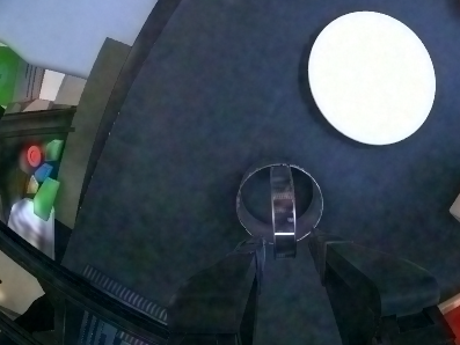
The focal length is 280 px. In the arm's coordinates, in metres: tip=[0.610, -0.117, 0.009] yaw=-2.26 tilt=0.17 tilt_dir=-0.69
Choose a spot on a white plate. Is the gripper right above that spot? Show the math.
White plate: at (388, 95)
Going straight down, the gripper lands at: (278, 200)
Error right in the image ≈ 0.084 m
Error up in the image ≈ 0.080 m
Image right, in the arm's axes = (cos(yaw), sin(yaw)) = (cos(-2.26), sin(-2.26)) = (-0.636, -0.772)
Image up, in the arm's axes = (-sin(yaw), cos(yaw)) = (0.772, -0.636)
Move = error right * image right + error up * image up = 0.084 * (-0.636, -0.772) + 0.080 * (0.772, -0.636) = (0.008, -0.116) m
New position = tip + move = (0.610, -0.117) + (0.008, -0.116) = (0.618, -0.233) m
Length of the move = sqrt(0.008^2 + (-0.116)^2) = 0.116 m
Lined up (within 0.02 m)? 0.116 >= 0.02, so no
